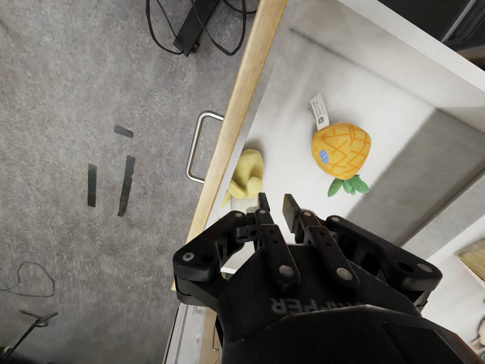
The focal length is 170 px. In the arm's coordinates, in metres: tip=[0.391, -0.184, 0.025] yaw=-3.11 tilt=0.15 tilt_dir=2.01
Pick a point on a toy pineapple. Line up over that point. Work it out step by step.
Toy pineapple: pixel (345, 148)
Spot straight below the gripper: (259, 162)
Offset right in the image ≈ 0.108 m
Offset up in the image ≈ 0.038 m
Image right, in the arm's axes = (cos(yaw), sin(yaw)) = (cos(-3.11), sin(-3.11)) = (-1.000, -0.032)
Image up, in the arm's axes = (-sin(yaw), cos(yaw)) = (0.032, -1.000)
Move = offset right × image right + offset up × image up = 0.108 × (-1.000, -0.032) + 0.038 × (0.032, -1.000) = (-0.107, -0.041) m
New position = tip + move = (0.391, -0.184) + (-0.107, -0.041) = (0.284, -0.225) m
Distance to move = √((-0.107)² + (-0.041)²) = 0.115 m
Lined up to begin with (within 0.02 m)? 0.115 ≥ 0.02, so no
